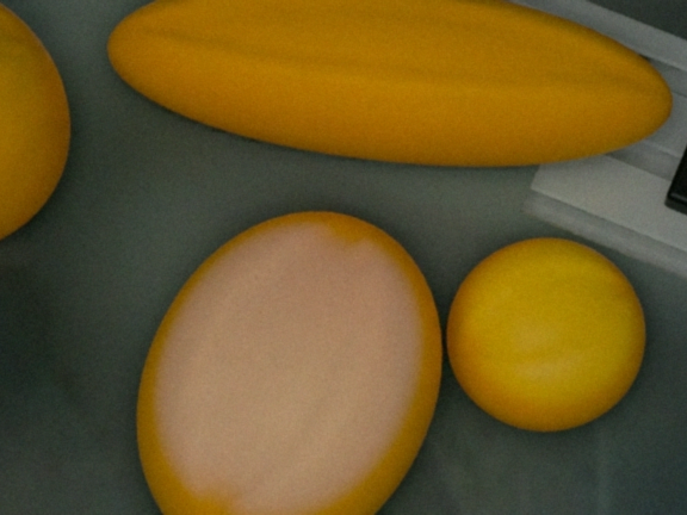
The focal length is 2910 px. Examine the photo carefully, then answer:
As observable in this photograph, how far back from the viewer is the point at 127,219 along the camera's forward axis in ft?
3.118

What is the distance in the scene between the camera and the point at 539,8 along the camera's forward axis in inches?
38.66

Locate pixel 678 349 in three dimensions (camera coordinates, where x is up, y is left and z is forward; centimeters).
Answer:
(-3.0, -10.8, 93.8)

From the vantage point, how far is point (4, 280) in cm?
94.3

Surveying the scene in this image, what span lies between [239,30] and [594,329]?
0.489ft

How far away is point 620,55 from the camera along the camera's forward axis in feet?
3.083

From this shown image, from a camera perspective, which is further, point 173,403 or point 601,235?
point 601,235

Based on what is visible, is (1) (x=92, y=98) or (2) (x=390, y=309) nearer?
(2) (x=390, y=309)

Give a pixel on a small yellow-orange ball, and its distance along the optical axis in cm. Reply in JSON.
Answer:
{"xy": [519, 337], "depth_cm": 91.1}

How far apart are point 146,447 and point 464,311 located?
0.360ft

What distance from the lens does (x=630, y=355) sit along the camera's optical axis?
3.008 feet

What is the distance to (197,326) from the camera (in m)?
0.897

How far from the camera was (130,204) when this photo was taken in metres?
0.952

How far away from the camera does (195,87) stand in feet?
3.075

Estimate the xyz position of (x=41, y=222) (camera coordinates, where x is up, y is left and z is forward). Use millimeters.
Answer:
(12, 99, 950)

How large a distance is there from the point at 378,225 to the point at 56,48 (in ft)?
0.407

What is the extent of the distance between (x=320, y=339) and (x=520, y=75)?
0.364ft
